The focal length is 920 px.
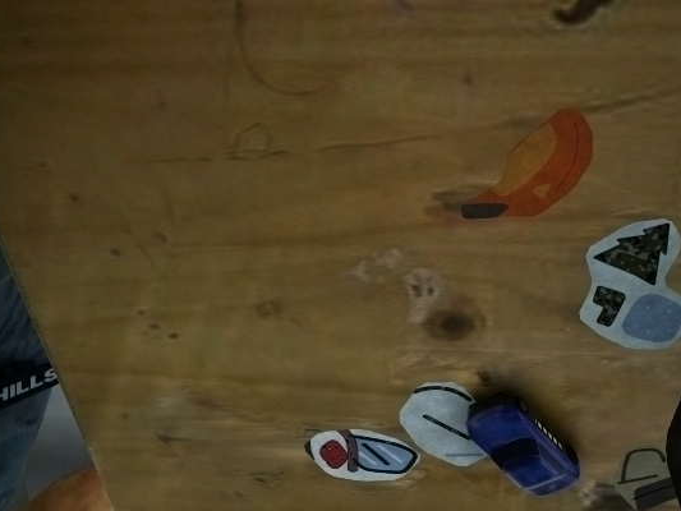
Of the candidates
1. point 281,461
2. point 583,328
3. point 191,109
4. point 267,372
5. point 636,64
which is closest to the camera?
point 636,64

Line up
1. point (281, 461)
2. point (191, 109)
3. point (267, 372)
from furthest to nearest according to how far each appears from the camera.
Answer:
point (281, 461)
point (267, 372)
point (191, 109)

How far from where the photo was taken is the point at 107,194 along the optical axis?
39.3 cm

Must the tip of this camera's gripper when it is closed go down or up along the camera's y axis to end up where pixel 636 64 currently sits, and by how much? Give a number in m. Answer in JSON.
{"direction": "up", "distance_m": 0.076}

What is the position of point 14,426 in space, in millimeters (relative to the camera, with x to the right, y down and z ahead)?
(-236, 124, 663)

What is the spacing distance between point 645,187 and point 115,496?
34.9 centimetres

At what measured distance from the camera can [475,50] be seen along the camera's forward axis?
33.2 centimetres

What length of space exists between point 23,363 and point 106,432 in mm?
217

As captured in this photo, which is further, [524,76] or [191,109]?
[191,109]

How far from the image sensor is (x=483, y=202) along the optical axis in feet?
1.23

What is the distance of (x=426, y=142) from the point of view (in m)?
0.36

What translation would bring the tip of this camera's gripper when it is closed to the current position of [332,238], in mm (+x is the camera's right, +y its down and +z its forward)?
(-1, -15, 276)

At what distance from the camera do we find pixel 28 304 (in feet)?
1.45

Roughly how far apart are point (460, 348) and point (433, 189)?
0.09 m

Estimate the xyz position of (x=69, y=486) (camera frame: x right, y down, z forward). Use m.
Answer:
(-0.324, 0.276, 1.093)

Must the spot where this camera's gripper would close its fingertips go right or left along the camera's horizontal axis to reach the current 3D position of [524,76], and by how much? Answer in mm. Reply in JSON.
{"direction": "right", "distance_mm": 70}

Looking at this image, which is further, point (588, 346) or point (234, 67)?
point (588, 346)

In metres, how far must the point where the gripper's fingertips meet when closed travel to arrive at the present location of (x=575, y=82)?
0.24

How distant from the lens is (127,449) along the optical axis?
505 mm

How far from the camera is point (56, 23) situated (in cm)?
34.4

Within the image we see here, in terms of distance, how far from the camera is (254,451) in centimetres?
49.4

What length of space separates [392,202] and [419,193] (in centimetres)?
1.2

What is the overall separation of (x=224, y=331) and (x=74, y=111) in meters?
0.13

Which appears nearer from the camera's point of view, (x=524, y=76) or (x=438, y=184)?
(x=524, y=76)

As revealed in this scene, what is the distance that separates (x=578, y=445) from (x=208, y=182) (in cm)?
22.9

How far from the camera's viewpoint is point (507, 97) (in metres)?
0.34

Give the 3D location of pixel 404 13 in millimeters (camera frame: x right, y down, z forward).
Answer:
(23, -86, 326)
